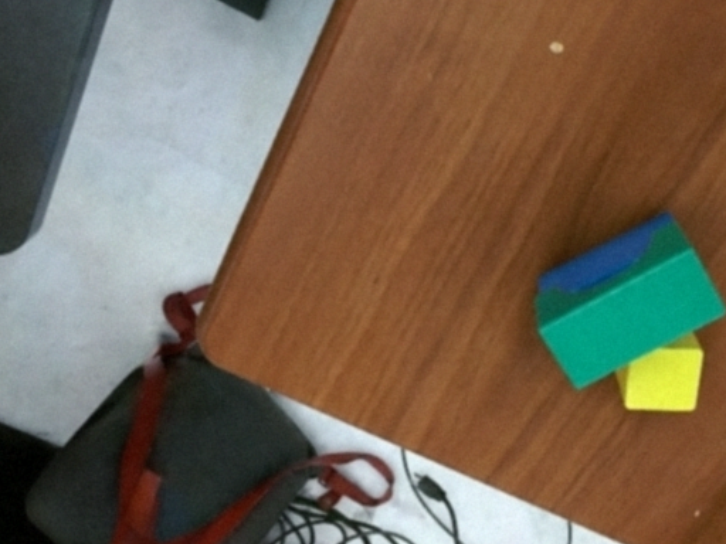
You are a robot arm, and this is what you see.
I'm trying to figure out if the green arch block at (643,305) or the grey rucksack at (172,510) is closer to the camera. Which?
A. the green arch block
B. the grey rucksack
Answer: A
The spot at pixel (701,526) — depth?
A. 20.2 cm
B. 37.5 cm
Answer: B
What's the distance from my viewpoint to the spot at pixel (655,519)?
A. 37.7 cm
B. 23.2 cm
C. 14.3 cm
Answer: A
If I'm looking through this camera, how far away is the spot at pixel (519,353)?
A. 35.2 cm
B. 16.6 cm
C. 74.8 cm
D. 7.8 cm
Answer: A
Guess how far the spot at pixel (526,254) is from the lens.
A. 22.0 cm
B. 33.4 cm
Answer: B
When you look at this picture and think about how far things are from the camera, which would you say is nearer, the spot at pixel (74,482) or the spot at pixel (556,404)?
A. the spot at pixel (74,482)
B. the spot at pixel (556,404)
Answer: B
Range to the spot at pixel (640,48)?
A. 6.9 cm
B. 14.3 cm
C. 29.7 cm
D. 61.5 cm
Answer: C
